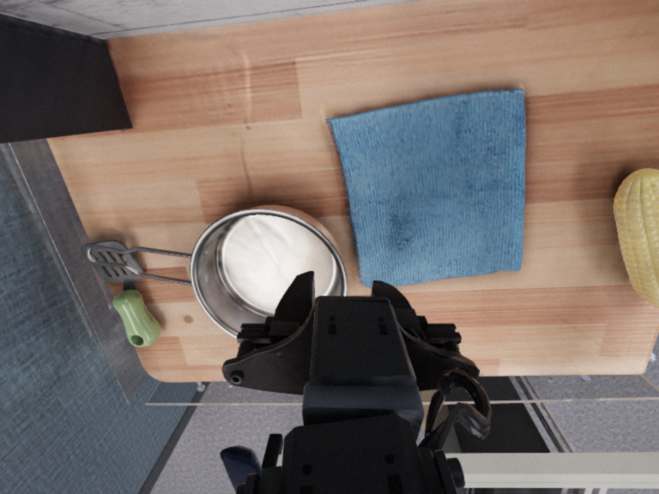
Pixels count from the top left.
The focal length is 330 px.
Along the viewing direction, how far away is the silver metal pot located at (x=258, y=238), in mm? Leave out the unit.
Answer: 225
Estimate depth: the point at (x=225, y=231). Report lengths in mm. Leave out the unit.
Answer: 223
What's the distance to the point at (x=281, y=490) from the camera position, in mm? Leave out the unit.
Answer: 69
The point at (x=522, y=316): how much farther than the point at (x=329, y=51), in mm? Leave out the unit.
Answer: 57
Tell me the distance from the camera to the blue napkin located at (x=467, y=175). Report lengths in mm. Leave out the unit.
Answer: 194
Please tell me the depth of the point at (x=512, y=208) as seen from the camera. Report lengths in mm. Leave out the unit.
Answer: 199
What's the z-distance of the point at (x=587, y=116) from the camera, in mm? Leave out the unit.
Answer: 183
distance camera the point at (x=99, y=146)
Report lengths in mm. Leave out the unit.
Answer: 209
